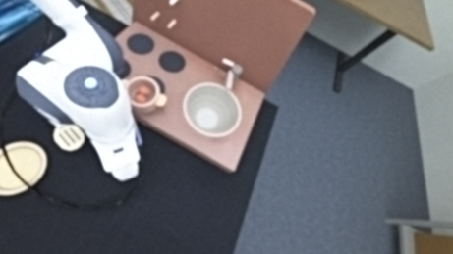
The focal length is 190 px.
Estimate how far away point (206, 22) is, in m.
0.613
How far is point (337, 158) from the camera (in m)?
1.654
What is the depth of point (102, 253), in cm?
46.6
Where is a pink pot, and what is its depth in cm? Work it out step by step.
Pixel: (139, 81)
Edges: (138, 76), (151, 110)
Span in the image = sqrt((151 - 138)^2 + (110 - 76)^2) = 36 px
True span: about 10.7 cm
Distance from the camera = focal length * true span / span in the image = 190 * 10.7 / 36 = 56.5 cm
